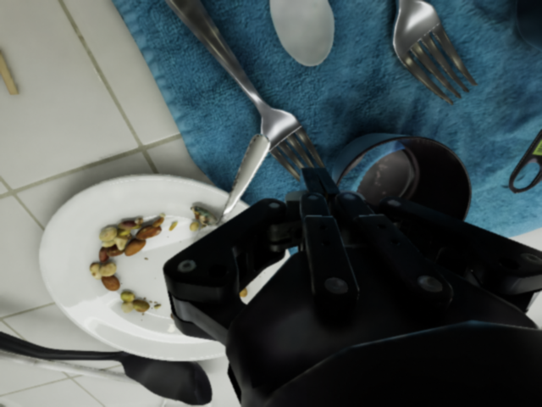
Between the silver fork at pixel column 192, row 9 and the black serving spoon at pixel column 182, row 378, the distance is 0.357 m.
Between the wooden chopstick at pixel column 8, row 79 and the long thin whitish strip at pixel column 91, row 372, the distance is 0.313 m.
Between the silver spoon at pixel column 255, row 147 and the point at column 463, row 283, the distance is 0.132 m.
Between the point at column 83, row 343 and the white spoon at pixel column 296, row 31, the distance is 0.366 m.
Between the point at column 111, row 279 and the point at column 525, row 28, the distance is 0.352 m.
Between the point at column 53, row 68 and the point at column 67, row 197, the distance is 0.096 m.
